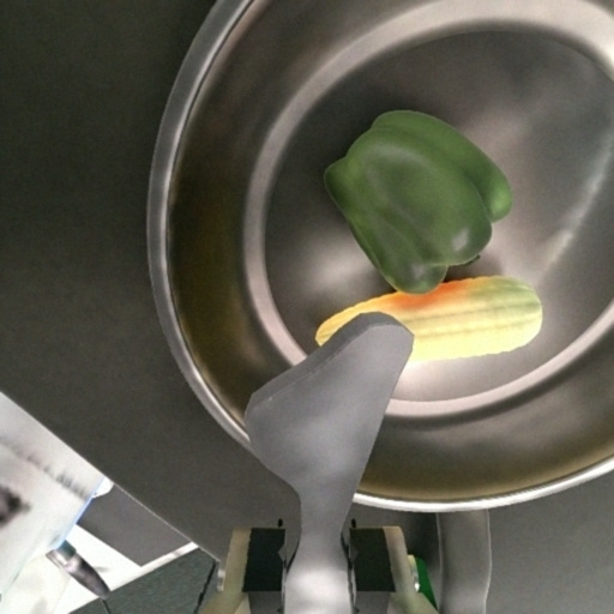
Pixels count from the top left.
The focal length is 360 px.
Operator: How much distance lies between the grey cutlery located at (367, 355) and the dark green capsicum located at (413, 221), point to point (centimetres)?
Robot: 5.7cm.
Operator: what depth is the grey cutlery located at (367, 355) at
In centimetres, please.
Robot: 7.1cm.
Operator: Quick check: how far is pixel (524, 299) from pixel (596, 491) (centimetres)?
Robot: 18.8cm.
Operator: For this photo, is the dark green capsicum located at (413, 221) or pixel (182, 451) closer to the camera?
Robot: The dark green capsicum located at (413, 221).
